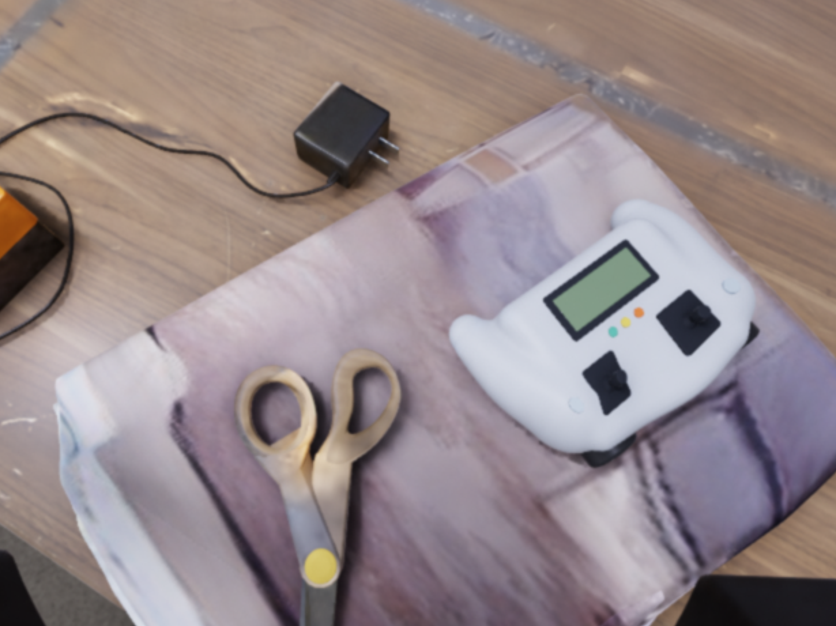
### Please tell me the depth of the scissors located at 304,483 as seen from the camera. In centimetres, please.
About 27.2cm.

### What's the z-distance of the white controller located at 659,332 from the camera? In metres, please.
About 0.268m.

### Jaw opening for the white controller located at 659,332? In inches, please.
About 3.5in.

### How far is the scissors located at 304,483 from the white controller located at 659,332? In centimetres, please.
About 19.6cm.

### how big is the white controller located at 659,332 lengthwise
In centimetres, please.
About 14.4cm.

